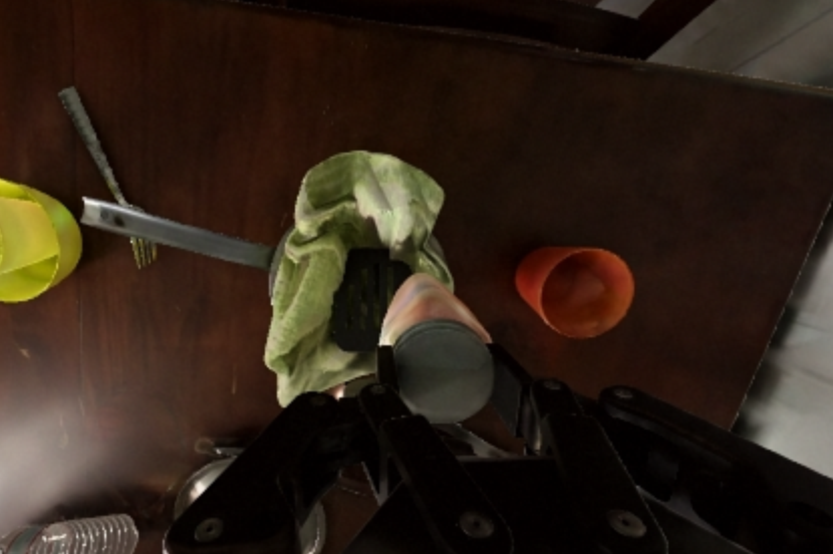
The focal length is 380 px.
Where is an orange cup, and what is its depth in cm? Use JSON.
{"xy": [591, 306], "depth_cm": 35.9}
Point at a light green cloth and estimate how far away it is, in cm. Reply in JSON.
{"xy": [334, 221], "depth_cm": 30.7}
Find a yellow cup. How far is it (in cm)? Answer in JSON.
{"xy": [5, 225], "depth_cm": 32.7}
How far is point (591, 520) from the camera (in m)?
0.07
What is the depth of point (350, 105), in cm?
36.9
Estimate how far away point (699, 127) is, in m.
0.36
